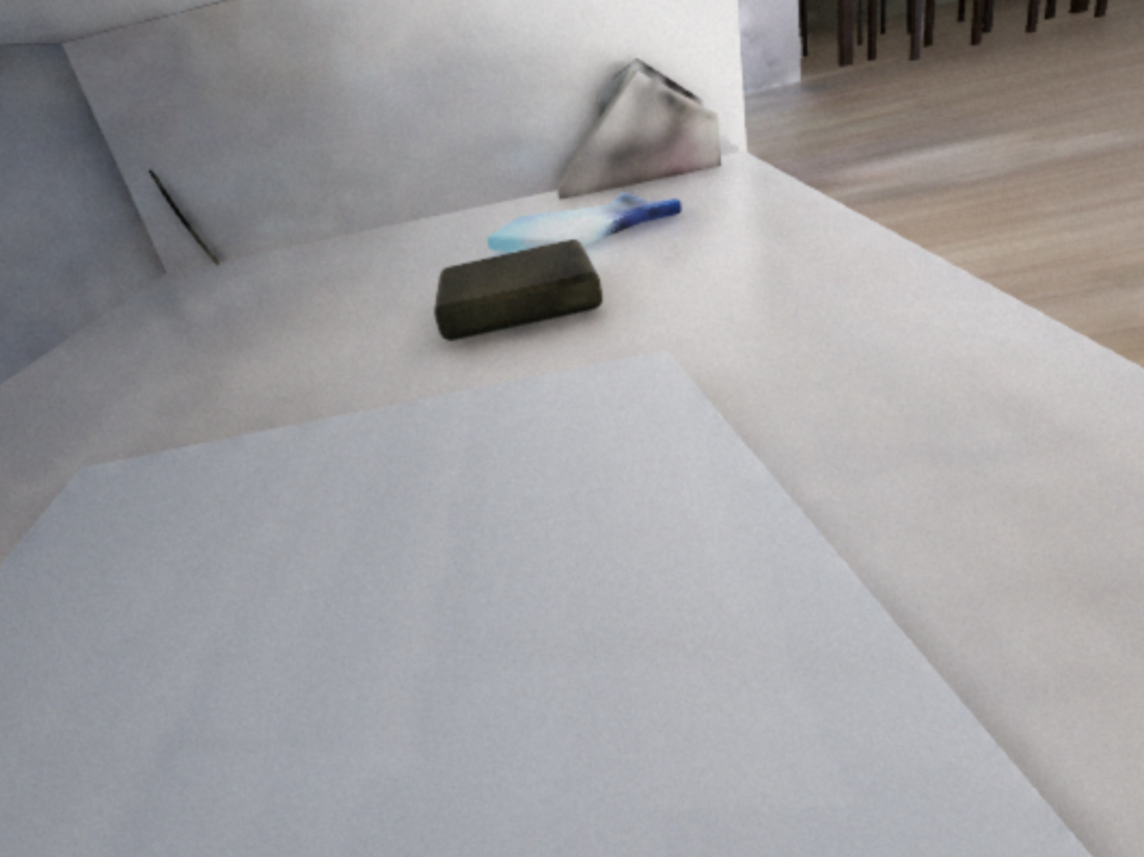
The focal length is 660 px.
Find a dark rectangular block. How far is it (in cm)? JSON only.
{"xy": [486, 288], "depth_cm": 27.9}
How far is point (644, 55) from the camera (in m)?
0.450
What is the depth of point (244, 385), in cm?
28.4
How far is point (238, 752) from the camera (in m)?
0.096
